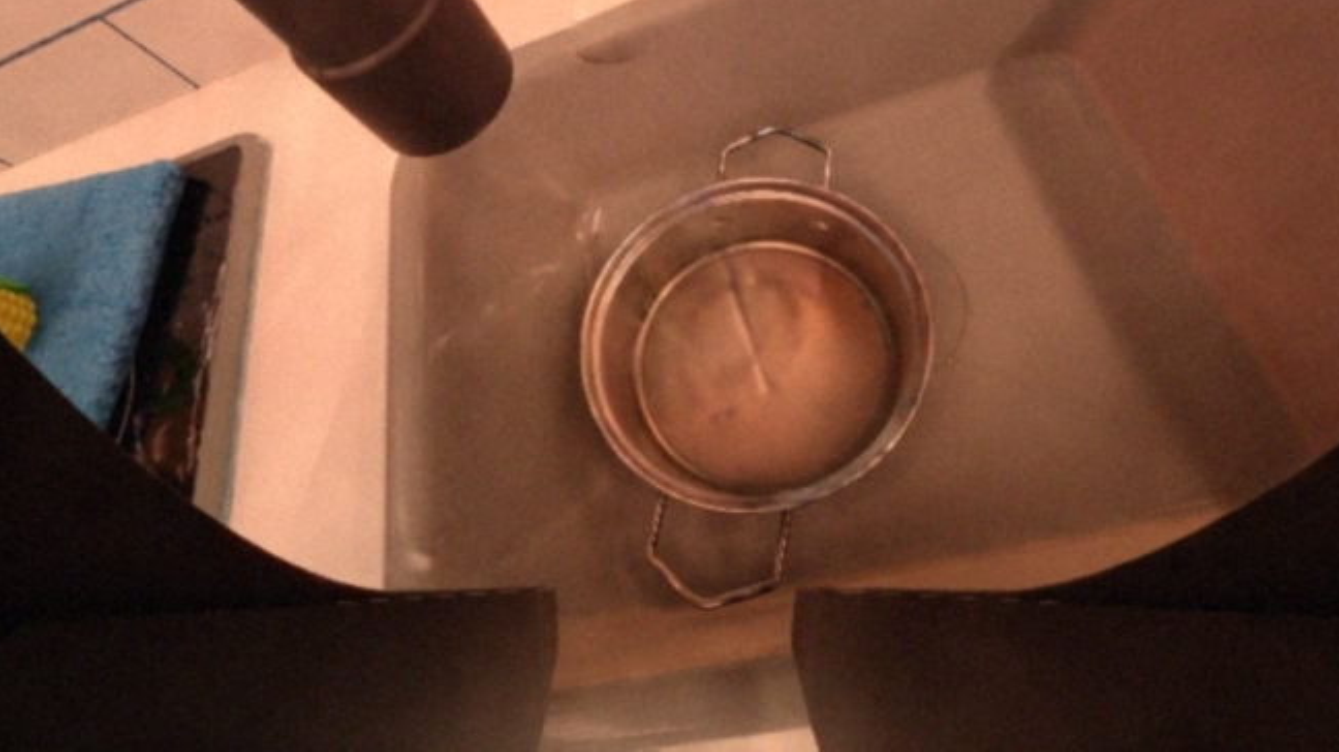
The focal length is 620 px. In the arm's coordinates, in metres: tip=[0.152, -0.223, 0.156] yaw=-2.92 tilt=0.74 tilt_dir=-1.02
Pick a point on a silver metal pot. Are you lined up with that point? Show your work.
Silver metal pot: at (759, 405)
Spot straight below the gripper: (737, 593)
Offset right in the image ~ 0.005 m
Offset up in the image ~ 0.052 m
Image right, in the arm's axes = (cos(yaw), sin(yaw)) = (cos(-2.92), sin(-2.92)) = (-0.976, -0.220)
Image up, in the arm's axes = (-sin(yaw), cos(yaw)) = (0.220, -0.976)
Move = offset right * image right + offset up * image up = 0.005 * (-0.976, -0.220) + 0.052 * (0.220, -0.976) = (0.007, -0.052) m
Goal = tip + move = (0.152, -0.223) + (0.007, -0.052) = (0.159, -0.275) m
Distance to move = sqrt(0.007**2 + (-0.052)**2) = 0.052 m
Lined up (within 0.02 m)? 0.052 >= 0.02, so no
